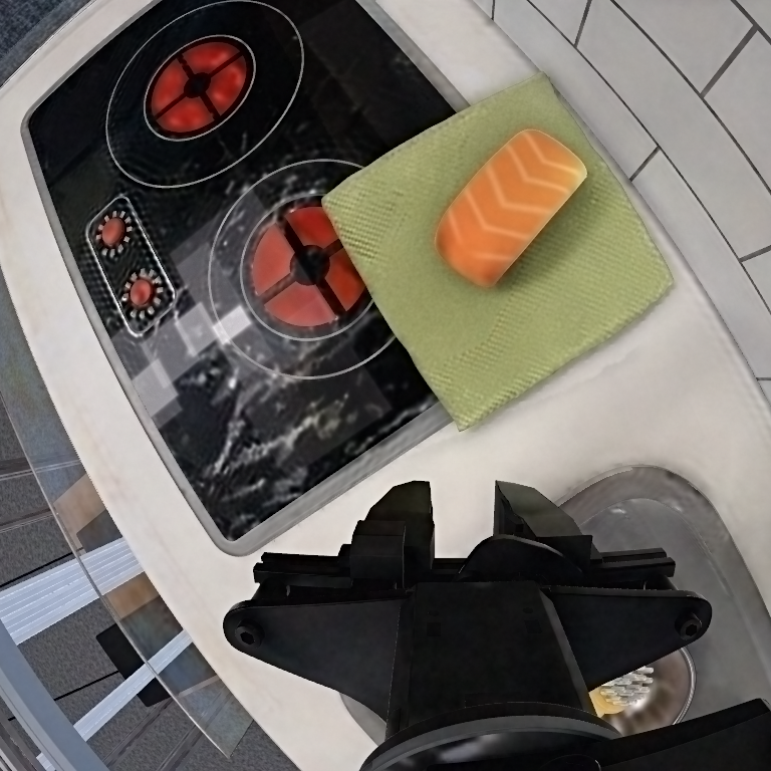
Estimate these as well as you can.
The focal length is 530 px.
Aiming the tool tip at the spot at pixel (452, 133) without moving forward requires 0.0 inches to the left and 5.3 inches up.
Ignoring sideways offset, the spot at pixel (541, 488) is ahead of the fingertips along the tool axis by 1.7 inches.
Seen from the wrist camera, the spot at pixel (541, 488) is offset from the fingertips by 1.3 inches to the right.
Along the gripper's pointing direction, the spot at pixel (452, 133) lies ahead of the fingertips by 2.1 inches.
